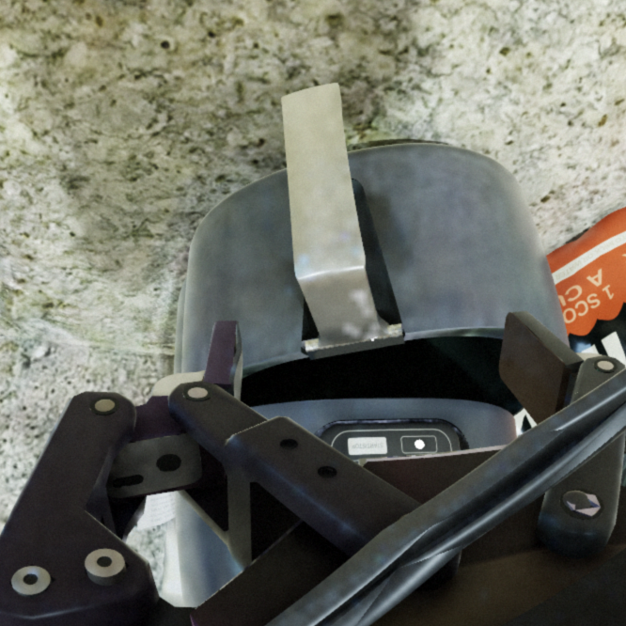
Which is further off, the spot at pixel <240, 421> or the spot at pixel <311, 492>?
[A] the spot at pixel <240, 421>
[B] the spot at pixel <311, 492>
[A] the spot at pixel <240, 421>
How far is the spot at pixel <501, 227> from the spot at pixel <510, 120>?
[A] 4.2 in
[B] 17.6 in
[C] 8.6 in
[A] 4.2 in
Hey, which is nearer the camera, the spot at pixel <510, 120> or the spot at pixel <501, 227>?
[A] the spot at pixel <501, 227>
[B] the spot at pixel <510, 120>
[A] the spot at pixel <501, 227>
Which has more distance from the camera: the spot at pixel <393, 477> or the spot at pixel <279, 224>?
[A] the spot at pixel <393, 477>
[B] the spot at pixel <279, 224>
[B] the spot at pixel <279, 224>
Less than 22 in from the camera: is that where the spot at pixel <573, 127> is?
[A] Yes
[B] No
[A] Yes
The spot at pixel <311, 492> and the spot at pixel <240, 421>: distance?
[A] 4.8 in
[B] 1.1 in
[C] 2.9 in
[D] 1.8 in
[B] 1.1 in
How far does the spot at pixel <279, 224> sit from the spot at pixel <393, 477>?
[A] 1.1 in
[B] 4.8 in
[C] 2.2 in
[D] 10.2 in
[D] 10.2 in
